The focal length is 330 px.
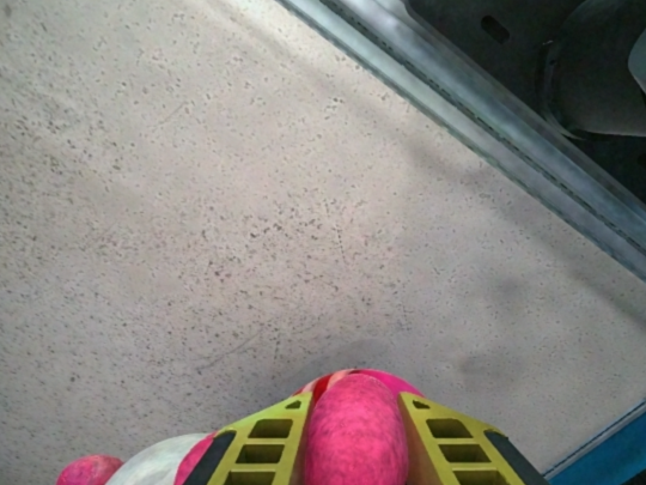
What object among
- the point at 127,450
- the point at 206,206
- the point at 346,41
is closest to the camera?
the point at 346,41

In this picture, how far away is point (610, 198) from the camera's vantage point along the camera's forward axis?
7.70 inches

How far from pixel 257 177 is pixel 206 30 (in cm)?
8.1

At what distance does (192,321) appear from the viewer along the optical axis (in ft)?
0.831

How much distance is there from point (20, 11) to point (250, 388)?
278 mm

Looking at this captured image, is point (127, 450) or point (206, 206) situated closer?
point (206, 206)

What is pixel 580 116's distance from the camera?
14.3 cm

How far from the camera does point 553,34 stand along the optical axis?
15.0 cm

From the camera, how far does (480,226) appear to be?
0.694 feet

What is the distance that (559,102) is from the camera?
15.0cm

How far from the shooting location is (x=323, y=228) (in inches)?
8.64

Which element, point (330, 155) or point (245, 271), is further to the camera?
point (245, 271)

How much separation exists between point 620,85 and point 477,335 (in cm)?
18.1

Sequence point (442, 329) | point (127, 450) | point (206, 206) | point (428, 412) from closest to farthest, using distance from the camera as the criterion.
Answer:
point (428, 412)
point (206, 206)
point (442, 329)
point (127, 450)

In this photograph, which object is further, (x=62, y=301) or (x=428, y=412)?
(x=62, y=301)

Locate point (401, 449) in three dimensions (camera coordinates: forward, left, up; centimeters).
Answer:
(10.2, -2.5, -6.6)

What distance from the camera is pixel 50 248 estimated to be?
0.239 metres

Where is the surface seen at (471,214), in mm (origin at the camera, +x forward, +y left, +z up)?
(209, -97, 18)

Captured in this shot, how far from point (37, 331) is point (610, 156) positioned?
402 mm

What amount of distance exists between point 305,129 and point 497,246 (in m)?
0.146

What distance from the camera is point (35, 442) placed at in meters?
0.312

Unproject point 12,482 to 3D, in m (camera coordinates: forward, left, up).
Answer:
(0.335, 0.305, -0.236)

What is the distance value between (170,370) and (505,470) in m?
0.262
